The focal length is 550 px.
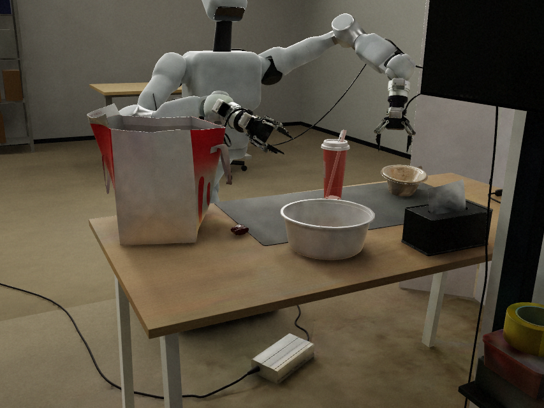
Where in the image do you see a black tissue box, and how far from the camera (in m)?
(439,228), 1.364 m

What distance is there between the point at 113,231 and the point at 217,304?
0.52m

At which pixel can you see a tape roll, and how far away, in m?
[521, 322], 1.058 m

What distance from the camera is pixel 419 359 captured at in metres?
2.23

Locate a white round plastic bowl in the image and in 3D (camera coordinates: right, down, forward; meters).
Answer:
(349, 230), at (0.185, 0.063, 1.307)

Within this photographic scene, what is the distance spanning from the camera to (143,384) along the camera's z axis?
204.4 cm

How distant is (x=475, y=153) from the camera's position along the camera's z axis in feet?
8.37

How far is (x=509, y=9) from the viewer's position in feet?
3.27

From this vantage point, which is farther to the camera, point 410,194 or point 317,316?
point 317,316

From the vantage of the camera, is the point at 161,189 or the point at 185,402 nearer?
the point at 161,189

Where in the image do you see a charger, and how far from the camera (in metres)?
(291, 349), 2.190 metres

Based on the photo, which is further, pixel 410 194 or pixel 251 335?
pixel 251 335

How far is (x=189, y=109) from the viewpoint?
171.2 centimetres

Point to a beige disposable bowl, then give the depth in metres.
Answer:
(402, 181), 1.795 metres

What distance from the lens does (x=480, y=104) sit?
97.78 inches

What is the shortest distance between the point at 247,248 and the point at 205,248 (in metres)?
0.11

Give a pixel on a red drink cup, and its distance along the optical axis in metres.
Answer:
(330, 165), 1.759 metres

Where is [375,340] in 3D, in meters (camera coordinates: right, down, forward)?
(0.448, 0.588, 2.371)

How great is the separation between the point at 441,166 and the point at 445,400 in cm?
109.7

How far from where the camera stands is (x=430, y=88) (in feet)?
3.92

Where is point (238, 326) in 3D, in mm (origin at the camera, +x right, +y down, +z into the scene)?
(-152, 548, 2460)

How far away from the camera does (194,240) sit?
142.5 centimetres

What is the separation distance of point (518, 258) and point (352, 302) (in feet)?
5.12
